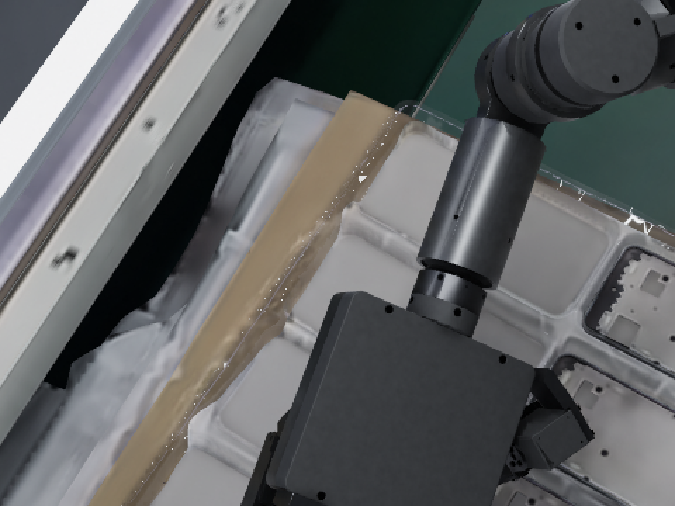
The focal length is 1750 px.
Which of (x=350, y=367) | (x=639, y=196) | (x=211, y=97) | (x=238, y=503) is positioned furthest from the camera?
(x=639, y=196)

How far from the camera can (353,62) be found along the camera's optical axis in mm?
1594

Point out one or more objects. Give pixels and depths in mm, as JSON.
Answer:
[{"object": "white plastic sheet", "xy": [279, 167], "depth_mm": 1295}, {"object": "brown cardboard sheet", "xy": [255, 271], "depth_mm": 1256}]

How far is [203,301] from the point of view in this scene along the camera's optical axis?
4.106 feet

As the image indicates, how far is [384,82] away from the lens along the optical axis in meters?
1.58

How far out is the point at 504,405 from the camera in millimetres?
1015

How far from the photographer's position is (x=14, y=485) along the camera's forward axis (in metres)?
1.23

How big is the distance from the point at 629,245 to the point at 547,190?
0.235 ft

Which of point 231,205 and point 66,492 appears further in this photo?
point 231,205

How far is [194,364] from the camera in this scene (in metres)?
1.23

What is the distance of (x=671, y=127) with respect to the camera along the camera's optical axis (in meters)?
1.55

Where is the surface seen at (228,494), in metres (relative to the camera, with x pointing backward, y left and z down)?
(-1.181, 0.074, 0.163)

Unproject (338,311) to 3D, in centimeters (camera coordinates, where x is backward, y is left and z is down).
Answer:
(-99.6, 0.0, 3.3)

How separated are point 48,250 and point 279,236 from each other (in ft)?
0.98

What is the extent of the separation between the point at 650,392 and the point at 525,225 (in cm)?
15.2

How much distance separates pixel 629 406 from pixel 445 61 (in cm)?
50.1

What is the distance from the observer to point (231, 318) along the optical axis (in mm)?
1241

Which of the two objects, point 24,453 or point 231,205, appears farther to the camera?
point 231,205
